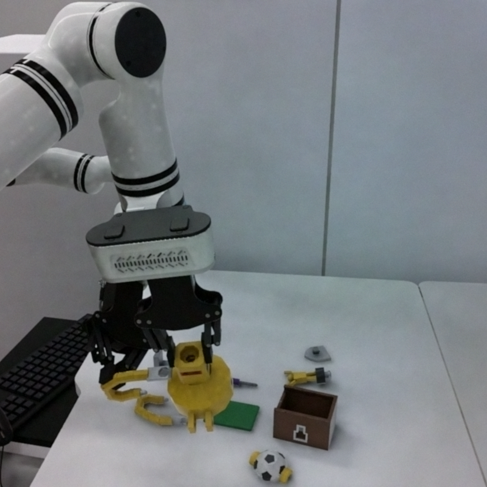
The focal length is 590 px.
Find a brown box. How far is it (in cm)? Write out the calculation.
Location: (309, 404)
Edge pixels: (298, 443), (311, 390)
Span in the image = sqrt((311 - 298)**2 + (443 - 390)**2) = 55 px
Real span ~ 7.5 cm
Depth = focal length * real span / span in the image = 590 * 7.5 / 55 = 80.5 cm
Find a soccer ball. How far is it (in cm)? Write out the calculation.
Location: (272, 464)
Edge pixels: (270, 482), (271, 450)
Span in the image = sqrt((271 - 270)**2 + (482 - 450)**2) = 32 px
Real span ~ 4.0 cm
Depth = focal length * real span / span in the image = 590 * 4.0 / 32 = 73.8 cm
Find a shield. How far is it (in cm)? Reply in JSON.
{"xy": [323, 355], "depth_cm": 100.1}
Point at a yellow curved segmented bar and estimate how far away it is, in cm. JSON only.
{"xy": [140, 376], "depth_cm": 65.5}
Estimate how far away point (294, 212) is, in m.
1.25
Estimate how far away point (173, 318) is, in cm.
59.7
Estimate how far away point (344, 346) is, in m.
1.04
